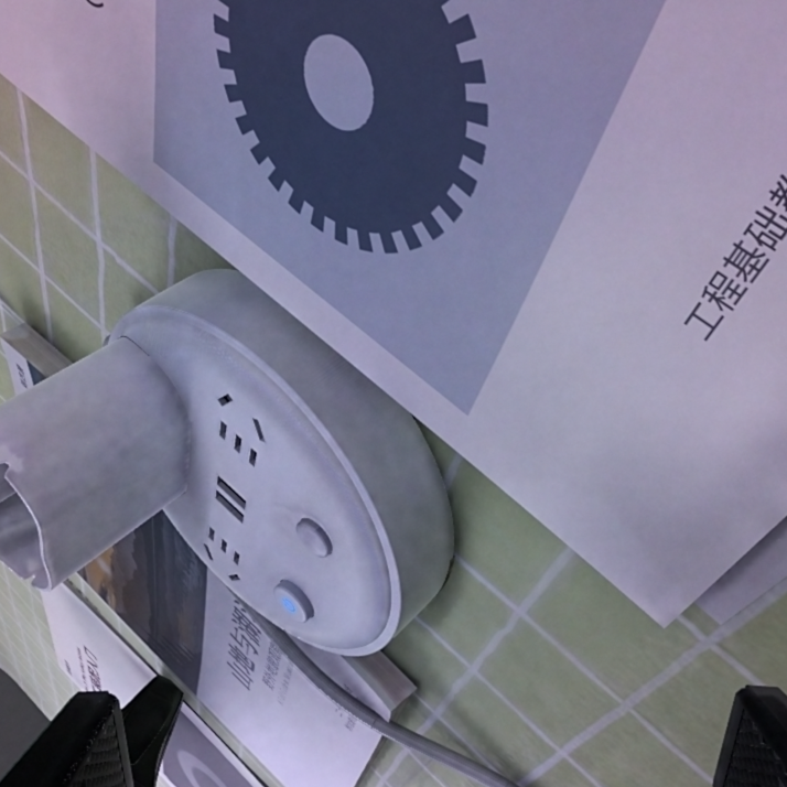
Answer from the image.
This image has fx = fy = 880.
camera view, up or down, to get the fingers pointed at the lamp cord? down
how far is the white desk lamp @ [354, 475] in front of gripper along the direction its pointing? 4.2 inches
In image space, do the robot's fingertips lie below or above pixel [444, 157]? below
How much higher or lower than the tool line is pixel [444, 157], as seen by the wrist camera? up 2.7 inches
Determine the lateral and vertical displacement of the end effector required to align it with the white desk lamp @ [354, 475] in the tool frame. left 0.5 inches, down 0.8 inches
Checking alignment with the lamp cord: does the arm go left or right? right
